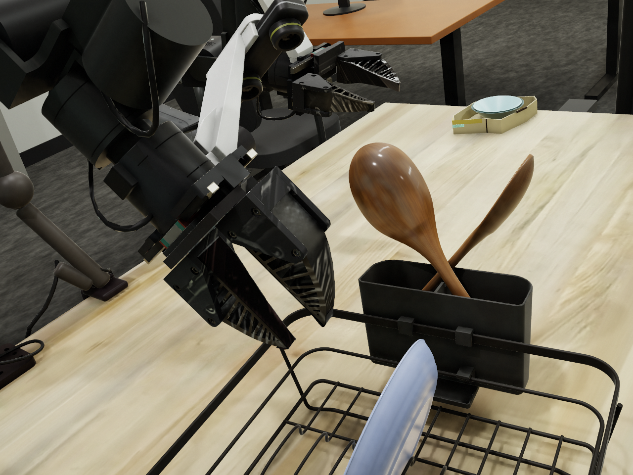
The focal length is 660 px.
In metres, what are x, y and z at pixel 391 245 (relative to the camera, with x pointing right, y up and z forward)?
(0.105, -0.011, 0.911)

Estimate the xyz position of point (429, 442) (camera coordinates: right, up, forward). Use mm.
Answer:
(102, -185, 593)

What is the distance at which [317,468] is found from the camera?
0.590m

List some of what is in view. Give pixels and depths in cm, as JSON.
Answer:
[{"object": "wooden spoon", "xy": [524, 170], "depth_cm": 54.0}, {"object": "brown wooden utensil", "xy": [378, 170], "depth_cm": 58.4}, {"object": "black wire rack", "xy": [593, 466], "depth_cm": 47.4}, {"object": "beige box", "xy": [465, 123], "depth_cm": 120.6}, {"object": "blue plate", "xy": [395, 416], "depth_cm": 41.8}]

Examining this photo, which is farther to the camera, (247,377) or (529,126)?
(529,126)

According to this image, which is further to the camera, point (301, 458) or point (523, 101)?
point (523, 101)

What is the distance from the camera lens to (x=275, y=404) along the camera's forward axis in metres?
0.672

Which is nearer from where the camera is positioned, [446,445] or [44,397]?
[446,445]

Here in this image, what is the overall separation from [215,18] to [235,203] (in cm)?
181.5

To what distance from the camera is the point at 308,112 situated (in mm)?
835

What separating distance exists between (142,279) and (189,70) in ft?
1.006

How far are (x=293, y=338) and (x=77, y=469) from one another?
0.319 metres

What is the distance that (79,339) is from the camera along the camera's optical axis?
84.4 cm

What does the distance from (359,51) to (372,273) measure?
1.367 ft

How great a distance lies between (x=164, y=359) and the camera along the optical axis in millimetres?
774

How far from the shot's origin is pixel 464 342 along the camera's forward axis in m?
0.566

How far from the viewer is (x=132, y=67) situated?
37.3 cm

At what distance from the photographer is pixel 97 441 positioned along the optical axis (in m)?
0.672
